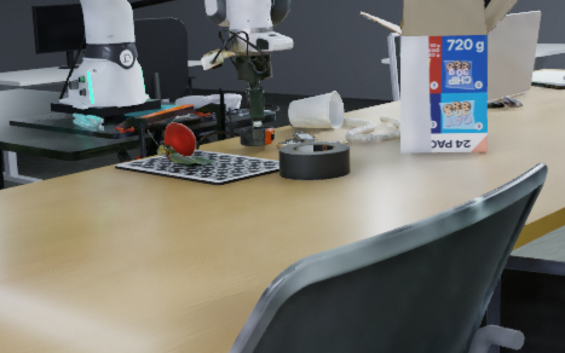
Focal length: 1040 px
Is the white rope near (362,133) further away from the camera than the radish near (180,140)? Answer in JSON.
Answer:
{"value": true}
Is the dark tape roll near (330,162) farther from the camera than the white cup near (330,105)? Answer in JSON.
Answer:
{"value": false}
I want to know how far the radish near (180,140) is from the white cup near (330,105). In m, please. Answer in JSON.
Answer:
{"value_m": 0.55}
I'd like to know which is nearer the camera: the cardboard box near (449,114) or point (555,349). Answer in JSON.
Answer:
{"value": "point (555,349)"}
